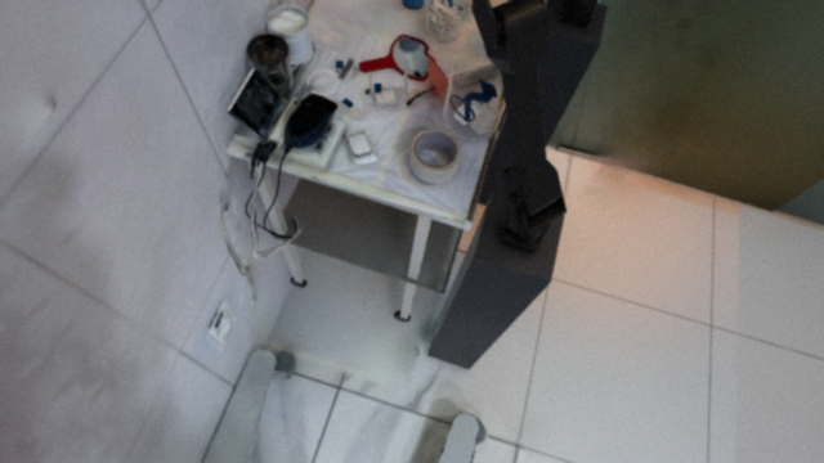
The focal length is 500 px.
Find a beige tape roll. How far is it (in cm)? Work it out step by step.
Pixel: (424, 172)
Endpoints: (435, 128), (435, 183)
Apparent span = 183 - 128 = 55 px
Actual span ≈ 10.3 cm
Distance = focal length · actual span / apparent span = 500 · 10.3 / 55 = 93.6 cm
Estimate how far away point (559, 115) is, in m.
1.34
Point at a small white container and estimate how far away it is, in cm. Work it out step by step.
Pixel: (361, 156)
Endpoints: (356, 131), (367, 163)
Apparent span = √((367 - 356)² + (163 - 131)²) = 34 px
Actual span ≈ 6.7 cm
Distance = focal length · actual span / apparent span = 500 · 6.7 / 34 = 98.5 cm
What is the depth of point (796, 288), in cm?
179.4
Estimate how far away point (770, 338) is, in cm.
170.2
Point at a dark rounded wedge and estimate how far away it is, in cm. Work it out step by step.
Pixel: (310, 111)
Endpoints: (290, 150), (324, 96)
Apparent span = √((324 - 290)² + (150 - 96)²) = 64 px
Actual span ≈ 12.3 cm
Distance = focal length · actual span / apparent span = 500 · 12.3 / 64 = 96.1 cm
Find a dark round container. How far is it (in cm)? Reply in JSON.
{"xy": [271, 54], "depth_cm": 95.3}
